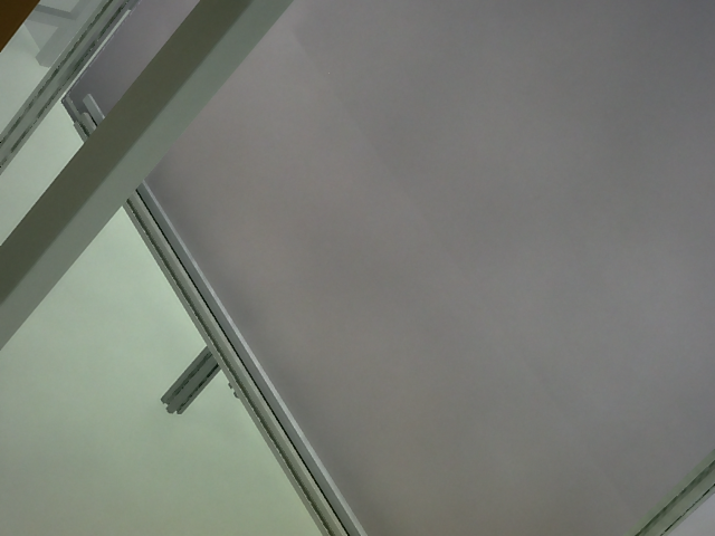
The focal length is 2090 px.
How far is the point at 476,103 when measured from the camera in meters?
2.871

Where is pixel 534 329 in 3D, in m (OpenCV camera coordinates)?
(0.236, 0.083, 2.786)

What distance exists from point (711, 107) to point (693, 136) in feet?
0.142

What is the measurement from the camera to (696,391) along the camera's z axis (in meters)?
2.632

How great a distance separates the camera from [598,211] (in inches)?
107.84

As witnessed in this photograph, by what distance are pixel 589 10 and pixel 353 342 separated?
58.1cm

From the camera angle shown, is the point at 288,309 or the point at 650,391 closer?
the point at 650,391

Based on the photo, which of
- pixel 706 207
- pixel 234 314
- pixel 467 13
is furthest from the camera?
pixel 234 314

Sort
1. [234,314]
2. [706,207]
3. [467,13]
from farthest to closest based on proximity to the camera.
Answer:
[234,314] > [467,13] > [706,207]

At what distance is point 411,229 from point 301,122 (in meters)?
0.263

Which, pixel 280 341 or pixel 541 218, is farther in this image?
pixel 280 341

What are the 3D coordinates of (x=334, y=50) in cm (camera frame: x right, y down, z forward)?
(-3.3, -31.5, 303.1)

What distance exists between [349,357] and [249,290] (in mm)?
214

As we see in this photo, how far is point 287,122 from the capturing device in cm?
307.5

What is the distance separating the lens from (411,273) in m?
2.916

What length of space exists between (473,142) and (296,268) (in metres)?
0.349

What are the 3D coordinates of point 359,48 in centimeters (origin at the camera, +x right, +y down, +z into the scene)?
(0.2, -31.6, 300.3)

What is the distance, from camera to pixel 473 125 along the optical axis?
287.1 cm

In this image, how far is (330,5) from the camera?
9.981 ft

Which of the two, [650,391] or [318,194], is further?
[318,194]

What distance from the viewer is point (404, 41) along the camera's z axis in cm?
295.4

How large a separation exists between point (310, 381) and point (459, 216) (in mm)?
344

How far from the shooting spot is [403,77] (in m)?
2.950
